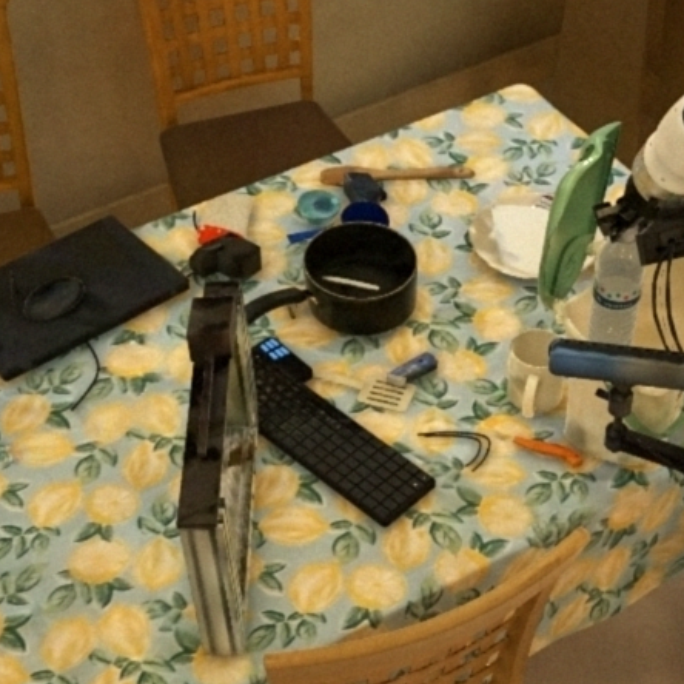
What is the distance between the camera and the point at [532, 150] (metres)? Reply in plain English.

The point at [532, 150] sits about 2.77 m away.

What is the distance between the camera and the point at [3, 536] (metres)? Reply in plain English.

The point at [3, 536] sits about 2.15 m away.

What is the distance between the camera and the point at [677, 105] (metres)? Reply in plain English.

The point at [677, 105] sits about 1.70 m away.

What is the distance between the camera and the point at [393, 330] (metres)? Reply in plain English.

The point at [393, 330] sits about 2.44 m away.

